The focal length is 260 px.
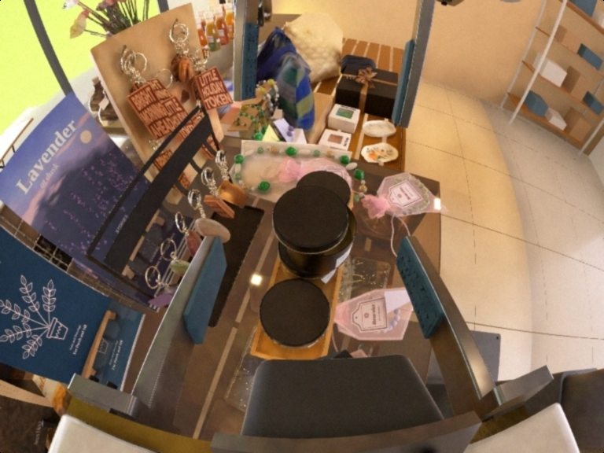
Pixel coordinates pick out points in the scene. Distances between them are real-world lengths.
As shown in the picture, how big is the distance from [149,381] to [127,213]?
1.022ft

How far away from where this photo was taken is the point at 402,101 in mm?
130

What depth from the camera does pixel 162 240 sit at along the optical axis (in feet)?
1.155

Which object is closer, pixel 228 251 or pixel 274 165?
pixel 228 251

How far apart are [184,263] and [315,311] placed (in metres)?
0.144

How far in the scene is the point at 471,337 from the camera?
0.074 meters

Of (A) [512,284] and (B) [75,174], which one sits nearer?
(B) [75,174]

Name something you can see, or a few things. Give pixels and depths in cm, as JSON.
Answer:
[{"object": "word tags", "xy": [152, 93], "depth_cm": 23.8}, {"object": "pink pouch", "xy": [395, 198], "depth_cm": 38.3}, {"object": "black keychain rack", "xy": [117, 263], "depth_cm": 17.8}]

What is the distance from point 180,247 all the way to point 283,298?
0.667 feet

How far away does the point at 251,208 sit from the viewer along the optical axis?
39.9cm

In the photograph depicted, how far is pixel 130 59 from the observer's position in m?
0.210

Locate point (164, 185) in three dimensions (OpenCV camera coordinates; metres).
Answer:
(-0.130, -0.039, 0.220)

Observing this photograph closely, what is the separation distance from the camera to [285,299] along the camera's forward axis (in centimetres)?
23.3

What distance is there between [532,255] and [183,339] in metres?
1.966

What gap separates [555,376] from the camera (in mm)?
212

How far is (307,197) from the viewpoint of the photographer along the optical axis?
230 mm

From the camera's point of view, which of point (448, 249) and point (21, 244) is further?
point (448, 249)

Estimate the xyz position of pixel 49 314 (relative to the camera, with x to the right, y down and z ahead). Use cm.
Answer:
(-29.7, 10.4, 18.8)
